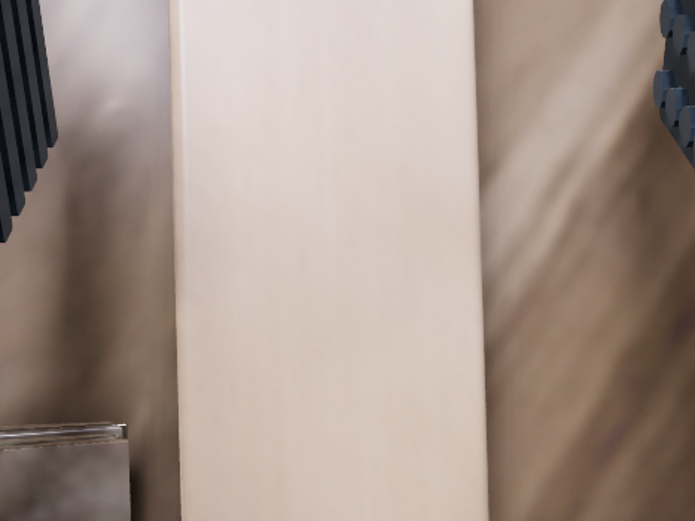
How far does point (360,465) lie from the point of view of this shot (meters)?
0.109 meters
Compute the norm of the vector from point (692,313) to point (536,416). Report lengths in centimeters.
1.9 centimeters
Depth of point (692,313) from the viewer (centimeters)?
12.3 centimeters
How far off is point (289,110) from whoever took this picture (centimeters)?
11.0 centimeters
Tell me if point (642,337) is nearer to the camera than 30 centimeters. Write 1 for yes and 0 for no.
1
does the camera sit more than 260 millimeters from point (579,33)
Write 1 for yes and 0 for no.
0
